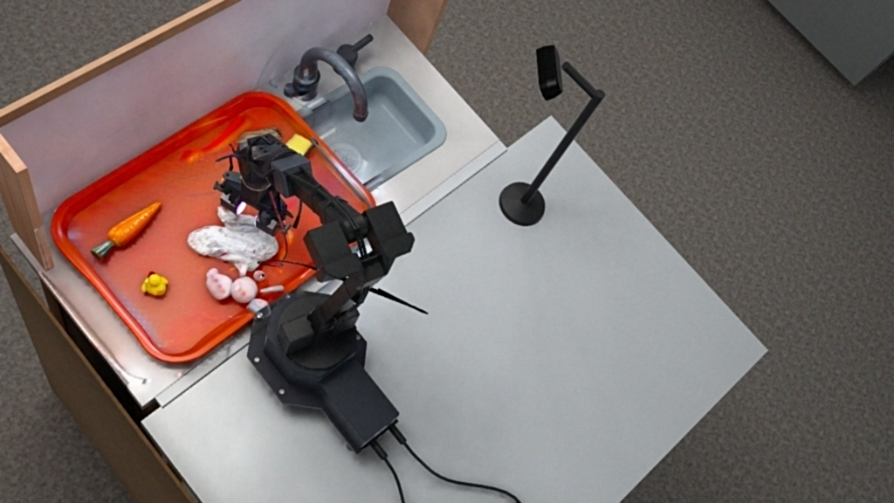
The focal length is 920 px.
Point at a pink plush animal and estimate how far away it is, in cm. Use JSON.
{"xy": [246, 290], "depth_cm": 128.7}
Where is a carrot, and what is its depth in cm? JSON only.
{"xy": [138, 220], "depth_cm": 129.6}
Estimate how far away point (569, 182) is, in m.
1.56
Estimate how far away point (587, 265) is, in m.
1.50
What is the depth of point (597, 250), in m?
1.52
